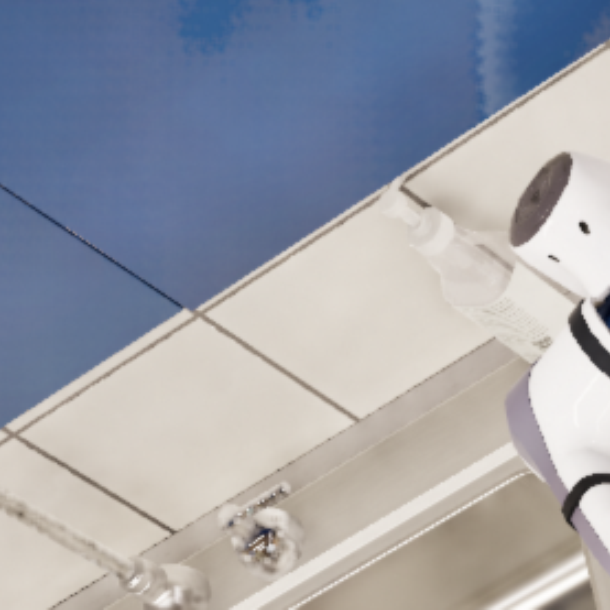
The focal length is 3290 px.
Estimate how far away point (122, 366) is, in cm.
264.6
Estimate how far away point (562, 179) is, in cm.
203.5
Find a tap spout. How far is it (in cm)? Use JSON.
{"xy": [3, 503], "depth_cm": 262.5}
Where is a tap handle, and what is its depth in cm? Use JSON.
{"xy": [236, 525], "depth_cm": 266.2}
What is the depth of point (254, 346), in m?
2.64
